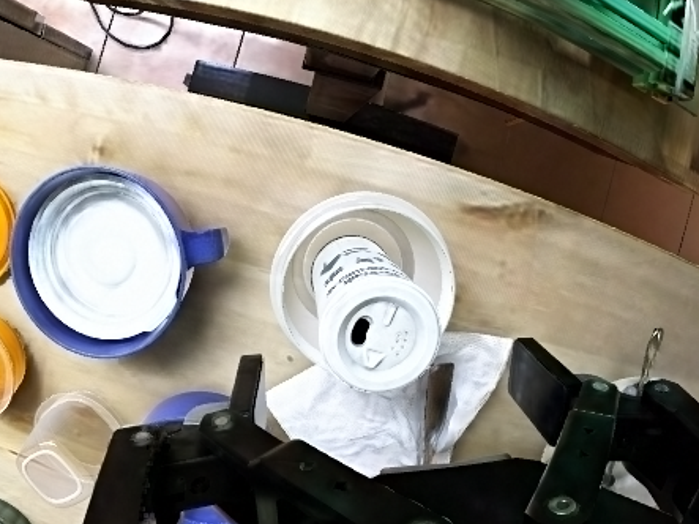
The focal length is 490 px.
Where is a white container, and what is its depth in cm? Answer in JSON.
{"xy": [381, 300], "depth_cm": 18.5}
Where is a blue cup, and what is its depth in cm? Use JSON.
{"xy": [210, 248], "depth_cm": 25.1}
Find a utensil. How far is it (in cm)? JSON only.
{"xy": [429, 444], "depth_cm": 30.8}
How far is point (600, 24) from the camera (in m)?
0.27
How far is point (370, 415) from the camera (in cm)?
31.5
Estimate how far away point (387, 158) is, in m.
0.28
